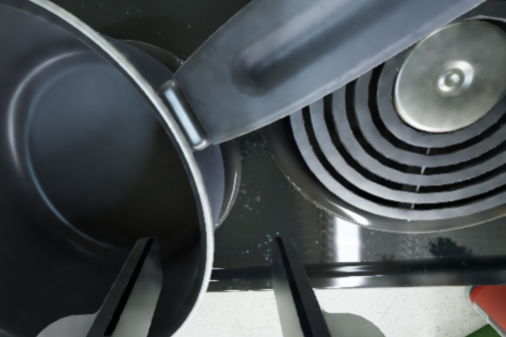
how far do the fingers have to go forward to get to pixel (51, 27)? 0.064 m.
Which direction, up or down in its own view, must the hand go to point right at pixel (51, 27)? Up.
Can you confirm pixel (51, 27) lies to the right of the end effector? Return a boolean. False
